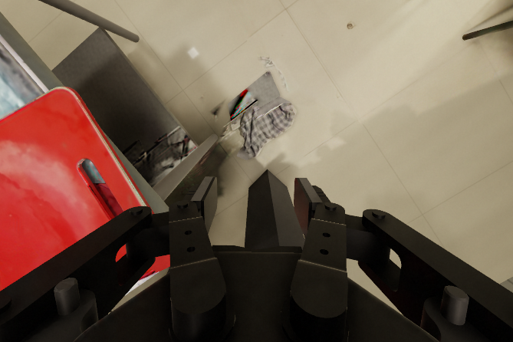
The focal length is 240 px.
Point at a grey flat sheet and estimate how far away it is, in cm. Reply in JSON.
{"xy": [263, 97], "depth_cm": 114.4}
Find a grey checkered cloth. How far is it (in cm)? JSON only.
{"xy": [261, 130], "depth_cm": 117.5}
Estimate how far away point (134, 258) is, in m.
0.099
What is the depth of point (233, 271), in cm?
6.9
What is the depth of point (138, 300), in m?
0.060
